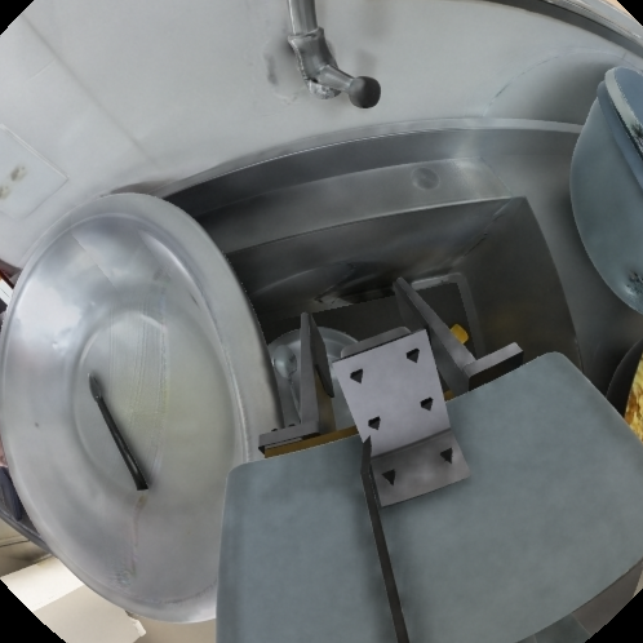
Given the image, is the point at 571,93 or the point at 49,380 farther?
the point at 49,380

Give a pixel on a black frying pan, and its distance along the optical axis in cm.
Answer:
(620, 382), 20.7 cm

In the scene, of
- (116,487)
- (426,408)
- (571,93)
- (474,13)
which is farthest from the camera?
(116,487)

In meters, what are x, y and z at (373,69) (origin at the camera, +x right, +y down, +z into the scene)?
(0.050, -0.242, 0.204)

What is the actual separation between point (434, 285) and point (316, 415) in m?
0.557

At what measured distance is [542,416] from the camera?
0.071 metres

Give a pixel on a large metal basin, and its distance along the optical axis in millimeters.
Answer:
(174, 324), 338 millimeters

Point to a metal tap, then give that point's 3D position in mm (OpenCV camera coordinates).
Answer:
[364,92], at (31, -166, 165)

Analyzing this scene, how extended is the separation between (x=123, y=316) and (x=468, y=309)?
2.127 feet

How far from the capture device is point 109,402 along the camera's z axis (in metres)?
0.336

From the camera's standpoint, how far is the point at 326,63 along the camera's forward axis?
16.1 centimetres

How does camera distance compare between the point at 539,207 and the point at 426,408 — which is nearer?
the point at 426,408

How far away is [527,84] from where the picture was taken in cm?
20.3

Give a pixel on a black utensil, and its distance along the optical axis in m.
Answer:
(134, 469), 0.301 m

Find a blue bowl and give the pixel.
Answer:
[638,256]

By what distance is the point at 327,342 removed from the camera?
0.437m

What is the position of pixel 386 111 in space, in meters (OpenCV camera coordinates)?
(0.073, -0.235, 0.263)

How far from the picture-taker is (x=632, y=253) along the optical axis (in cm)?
16.5

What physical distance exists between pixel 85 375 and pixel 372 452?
0.471 metres

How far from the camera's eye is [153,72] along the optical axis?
0.157 meters

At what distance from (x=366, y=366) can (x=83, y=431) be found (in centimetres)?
49.9

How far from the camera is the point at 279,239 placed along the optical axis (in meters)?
0.344
